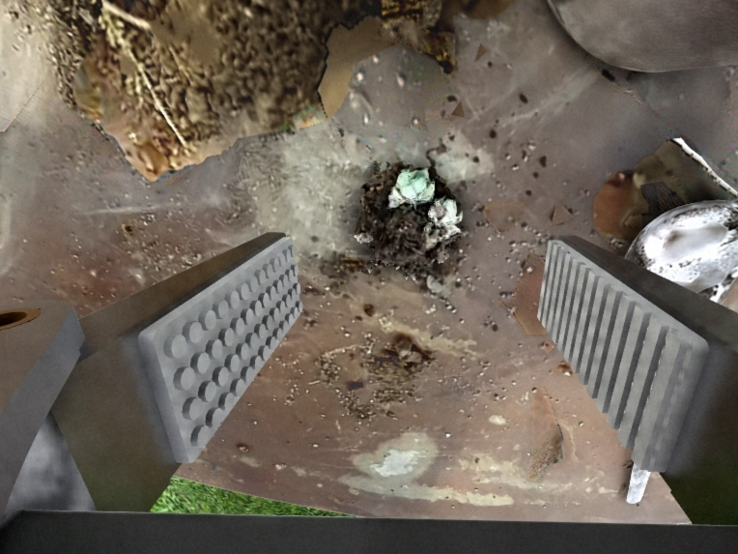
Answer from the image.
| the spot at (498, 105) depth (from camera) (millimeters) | 159 |
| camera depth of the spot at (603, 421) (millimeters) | 212 |
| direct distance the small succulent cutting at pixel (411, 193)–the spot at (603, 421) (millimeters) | 189 |
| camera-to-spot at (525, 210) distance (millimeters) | 171 |
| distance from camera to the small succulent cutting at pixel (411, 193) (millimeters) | 159 |
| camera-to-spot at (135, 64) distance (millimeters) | 176 |
